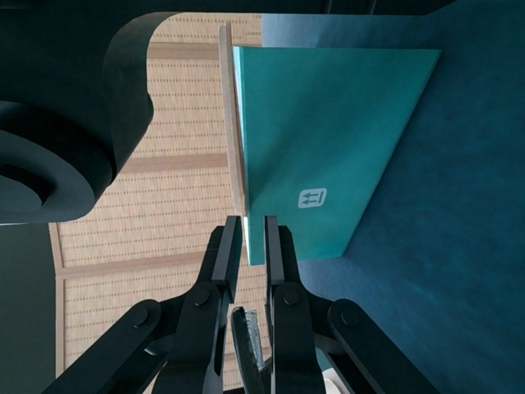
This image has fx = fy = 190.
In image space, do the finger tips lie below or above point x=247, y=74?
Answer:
below
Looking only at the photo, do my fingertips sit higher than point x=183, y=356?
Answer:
yes
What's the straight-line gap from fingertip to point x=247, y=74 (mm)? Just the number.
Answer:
77
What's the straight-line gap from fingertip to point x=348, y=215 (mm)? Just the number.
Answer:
92
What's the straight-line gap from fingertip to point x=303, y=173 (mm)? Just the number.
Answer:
51
